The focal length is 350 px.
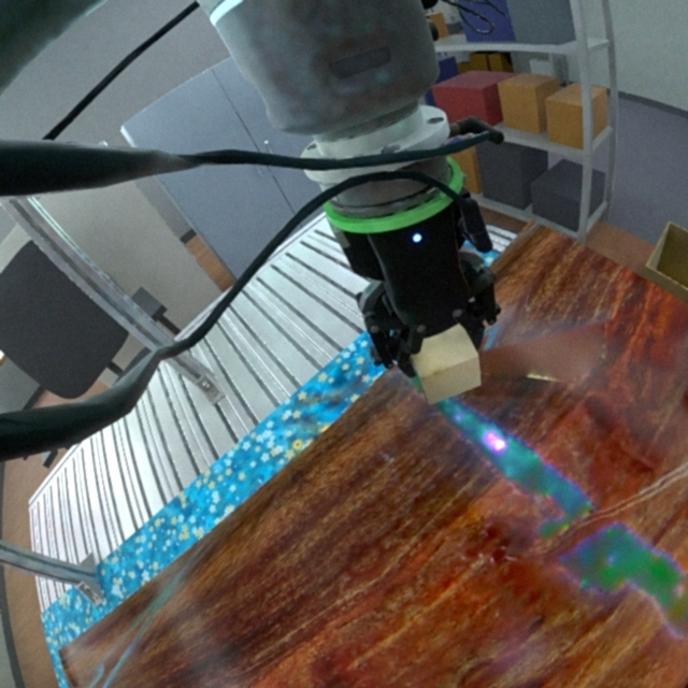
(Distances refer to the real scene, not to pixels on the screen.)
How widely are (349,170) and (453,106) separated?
5.235 ft

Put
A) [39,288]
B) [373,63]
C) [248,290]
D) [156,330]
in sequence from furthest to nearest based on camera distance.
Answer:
1. [39,288]
2. [248,290]
3. [156,330]
4. [373,63]

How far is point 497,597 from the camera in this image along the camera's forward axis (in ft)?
0.804

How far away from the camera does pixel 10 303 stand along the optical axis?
31.71 inches

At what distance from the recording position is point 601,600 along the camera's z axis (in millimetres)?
197

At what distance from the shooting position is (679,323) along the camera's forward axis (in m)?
0.301

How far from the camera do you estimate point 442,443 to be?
36.2 cm

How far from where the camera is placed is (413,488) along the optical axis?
34.4cm

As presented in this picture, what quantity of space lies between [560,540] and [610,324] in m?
0.272

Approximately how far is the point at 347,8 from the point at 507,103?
150.1cm

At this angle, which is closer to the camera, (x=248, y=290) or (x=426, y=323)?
(x=426, y=323)

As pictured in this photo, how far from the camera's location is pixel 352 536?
0.335m

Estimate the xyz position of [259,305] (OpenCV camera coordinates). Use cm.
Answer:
(-16.2, -7.3, 64.9)

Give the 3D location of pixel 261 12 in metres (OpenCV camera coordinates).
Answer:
(-0.032, -0.130, 0.089)

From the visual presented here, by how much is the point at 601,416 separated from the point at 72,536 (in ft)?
2.928

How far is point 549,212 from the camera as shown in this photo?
4.282 feet

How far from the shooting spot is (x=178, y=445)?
501mm

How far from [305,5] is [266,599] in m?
0.486

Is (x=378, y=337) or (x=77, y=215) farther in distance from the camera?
(x=77, y=215)

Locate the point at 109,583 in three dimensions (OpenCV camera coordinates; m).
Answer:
(-0.387, 0.394, 0.381)

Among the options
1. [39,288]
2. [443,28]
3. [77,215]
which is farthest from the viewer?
[443,28]

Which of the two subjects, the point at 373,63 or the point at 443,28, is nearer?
the point at 373,63

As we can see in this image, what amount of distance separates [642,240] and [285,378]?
5.872ft
